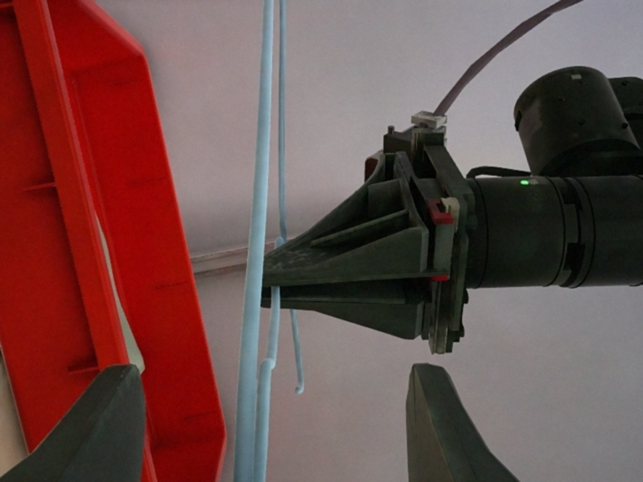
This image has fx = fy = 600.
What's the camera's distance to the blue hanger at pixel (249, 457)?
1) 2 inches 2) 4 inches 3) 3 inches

2

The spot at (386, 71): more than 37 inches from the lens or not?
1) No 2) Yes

1

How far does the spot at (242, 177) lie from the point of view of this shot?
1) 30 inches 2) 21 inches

1

